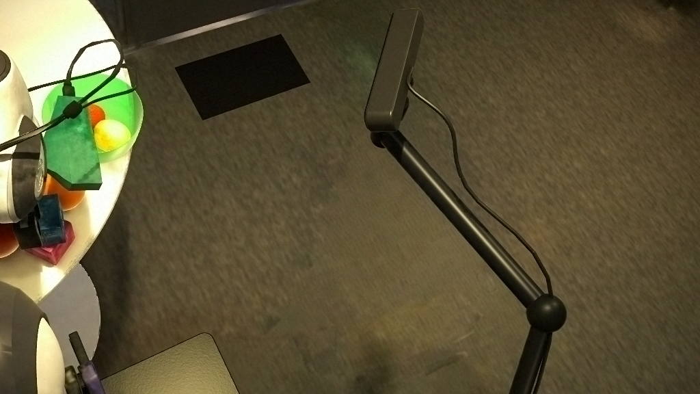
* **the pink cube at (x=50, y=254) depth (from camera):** 106 cm
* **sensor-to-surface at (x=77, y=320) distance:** 211 cm
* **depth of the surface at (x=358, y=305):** 232 cm
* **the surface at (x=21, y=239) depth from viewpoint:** 94 cm
